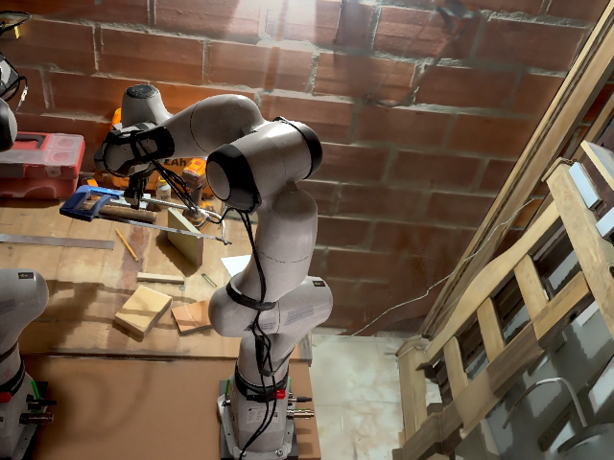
Depth reading at the small wooden strip at (145, 276)?
A. 5.8 ft
B. 9.0 ft
A. 5.8 ft
Which is the more distant of the surface at (220, 155) and the surface at (36, 105)?
A. the surface at (220, 155)
B. the surface at (36, 105)
B. the surface at (36, 105)
whether the tan flat block at (154, 305) is farther from the viewer than the bed headboard at (420, 424)
A. No
B. Yes
A. No
Judge whether the hacksaw at (72, 213) lies more than 10 ft away from the camera.
A. Yes
B. No
B. No
Report the point-to-point distance between the tan flat block at (154, 305) and the small wooden strip at (145, 276).
A. 0.2 ft
B. 0.4 ft
C. 0.1 ft
B. 0.4 ft
What's the camera depth reading for the surface at (364, 53)?
A. 3.5 ft
B. 6.2 ft
B. 6.2 ft
How far does the surface at (443, 40) lie from the point of view of this shot?
A. 2.2 ft
B. 3.7 ft
C. 6.2 ft
C. 6.2 ft
